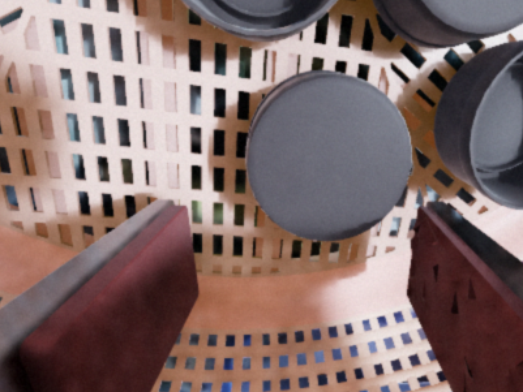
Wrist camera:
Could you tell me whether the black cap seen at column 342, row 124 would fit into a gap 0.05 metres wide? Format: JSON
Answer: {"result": true}
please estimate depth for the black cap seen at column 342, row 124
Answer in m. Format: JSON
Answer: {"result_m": 0.065}
